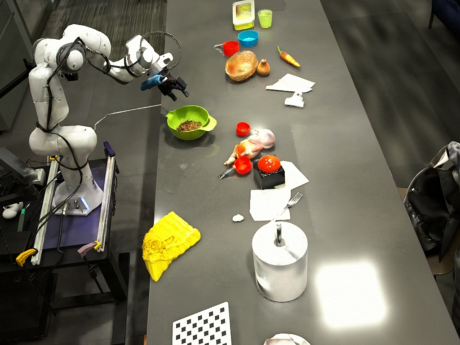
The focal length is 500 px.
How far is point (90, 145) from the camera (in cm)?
189.3
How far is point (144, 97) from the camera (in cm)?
414.0
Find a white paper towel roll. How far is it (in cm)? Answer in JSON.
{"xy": [278, 267], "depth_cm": 150.3}
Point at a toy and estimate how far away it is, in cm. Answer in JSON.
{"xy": [265, 139], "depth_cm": 214.4}
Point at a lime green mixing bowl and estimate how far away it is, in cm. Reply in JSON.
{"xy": [199, 113], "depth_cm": 233.1}
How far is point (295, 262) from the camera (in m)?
1.503
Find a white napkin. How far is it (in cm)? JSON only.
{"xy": [265, 205], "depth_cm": 195.9}
